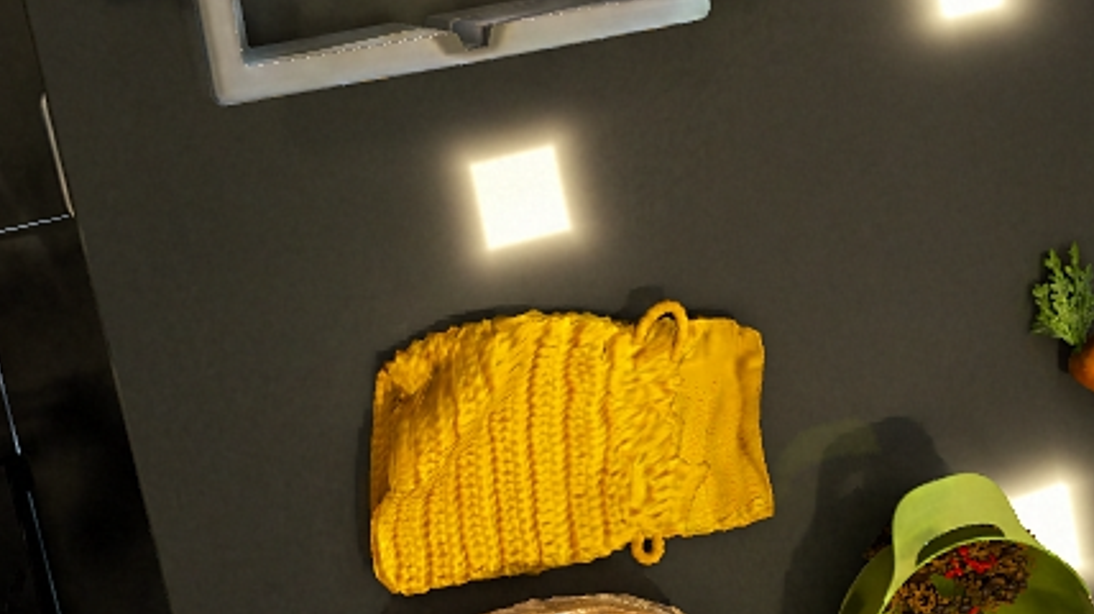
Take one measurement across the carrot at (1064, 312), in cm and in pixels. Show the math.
Physical size ≈ 9.8 cm
Edges: (1051, 248), (1080, 383)
Size in pixels = √((1080 - 1051)² + (383 - 248)²) = 138 px
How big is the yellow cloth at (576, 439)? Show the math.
Physical size ≈ 26.5 cm
Edges: (371, 465), (759, 416)
Size in pixels = √((759 - 371)² + (465 - 416)²) = 391 px
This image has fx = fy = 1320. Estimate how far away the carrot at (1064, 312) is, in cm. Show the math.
Depth = focal length × physical size / size in pixels = 1320 × 9.8 / 138 = 93.7 cm
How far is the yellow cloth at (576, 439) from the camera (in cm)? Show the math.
Depth = focal length × physical size / size in pixels = 1320 × 26.5 / 391 = 89.5 cm
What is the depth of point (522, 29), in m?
0.704
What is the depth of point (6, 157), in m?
1.684
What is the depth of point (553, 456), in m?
0.878
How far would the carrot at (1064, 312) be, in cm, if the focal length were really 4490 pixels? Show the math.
Depth = focal length × physical size / size in pixels = 4490 × 9.8 / 138 = 318.9 cm
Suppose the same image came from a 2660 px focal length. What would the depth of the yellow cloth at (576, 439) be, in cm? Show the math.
Depth = focal length × physical size / size in pixels = 2660 × 26.5 / 391 = 180.3 cm
